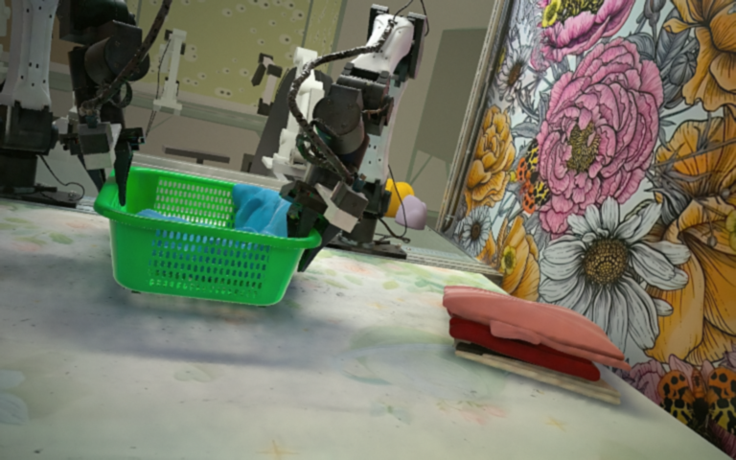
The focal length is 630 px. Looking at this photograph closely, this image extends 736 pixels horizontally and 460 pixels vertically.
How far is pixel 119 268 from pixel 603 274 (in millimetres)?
733

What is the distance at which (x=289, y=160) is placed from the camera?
1.950 metres

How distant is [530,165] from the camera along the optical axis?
1.279 m

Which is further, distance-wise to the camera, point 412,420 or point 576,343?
point 576,343

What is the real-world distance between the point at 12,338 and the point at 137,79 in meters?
0.345

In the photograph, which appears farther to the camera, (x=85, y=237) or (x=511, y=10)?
(x=511, y=10)

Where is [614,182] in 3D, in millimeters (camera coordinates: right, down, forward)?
(405, -78, 1030)

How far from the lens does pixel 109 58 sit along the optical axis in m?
0.746

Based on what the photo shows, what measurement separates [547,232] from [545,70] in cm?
34.7

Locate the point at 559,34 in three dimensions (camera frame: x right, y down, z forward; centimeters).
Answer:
(38.3, -39.1, 125.7)

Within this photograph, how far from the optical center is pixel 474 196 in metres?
1.481

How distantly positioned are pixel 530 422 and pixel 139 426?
39.7 cm

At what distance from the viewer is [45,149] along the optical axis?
1.027m

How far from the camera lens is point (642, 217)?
95.8cm

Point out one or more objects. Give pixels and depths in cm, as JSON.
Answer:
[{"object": "green plastic basket", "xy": [126, 245], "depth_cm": 69.9}]

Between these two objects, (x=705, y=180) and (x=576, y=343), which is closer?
(x=576, y=343)

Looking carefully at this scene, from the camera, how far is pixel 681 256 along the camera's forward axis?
2.874 feet

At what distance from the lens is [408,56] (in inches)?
41.62
